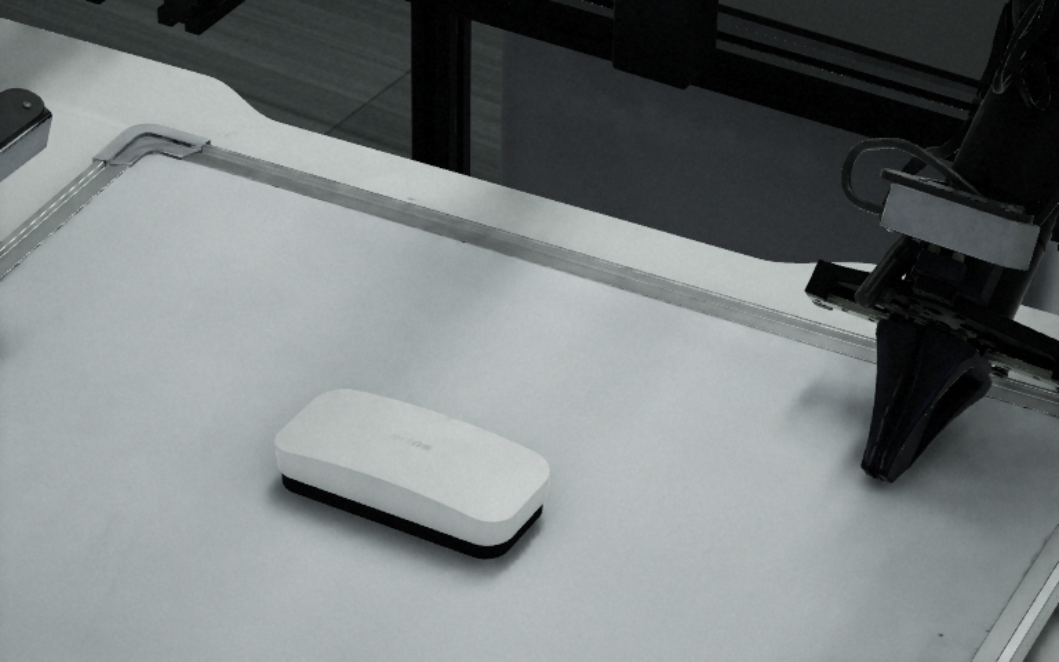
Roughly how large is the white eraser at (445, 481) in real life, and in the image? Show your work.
Real size ≈ 13.1 cm
Opposite edges: (286, 424), (540, 515)
Apparent size = √((540 − 286)² + (515 − 424)²) = 270 px
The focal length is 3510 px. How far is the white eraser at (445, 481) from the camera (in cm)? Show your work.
Depth = focal length × real size ÷ apparent size = 3510 × 13.1 ÷ 270 = 170.3 cm
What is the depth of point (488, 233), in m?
1.856
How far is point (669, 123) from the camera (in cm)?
232.2
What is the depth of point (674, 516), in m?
1.660
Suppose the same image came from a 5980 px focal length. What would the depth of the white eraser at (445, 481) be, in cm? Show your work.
Depth = focal length × real size ÷ apparent size = 5980 × 13.1 ÷ 270 = 290.1 cm
